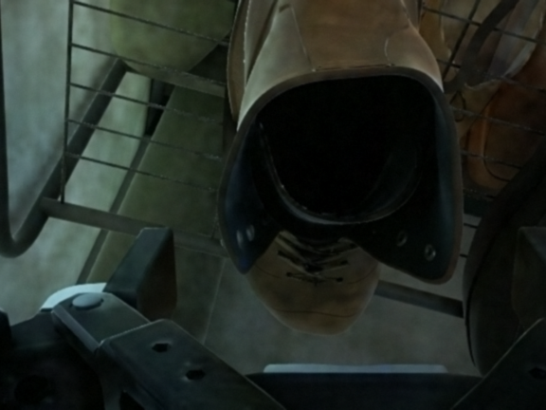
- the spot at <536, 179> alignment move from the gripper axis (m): 0.12 right, 0.05 down
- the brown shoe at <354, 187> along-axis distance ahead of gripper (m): 0.21
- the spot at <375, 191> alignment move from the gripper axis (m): 0.02 right, 0.02 down
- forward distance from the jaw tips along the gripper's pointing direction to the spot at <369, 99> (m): 0.19
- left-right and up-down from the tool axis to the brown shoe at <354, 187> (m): 0.01 right, 0.05 down
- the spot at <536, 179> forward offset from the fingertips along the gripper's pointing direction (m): 0.21
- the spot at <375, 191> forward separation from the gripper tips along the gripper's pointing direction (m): 0.11
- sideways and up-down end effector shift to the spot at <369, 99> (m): 0.02 right, 0.00 up
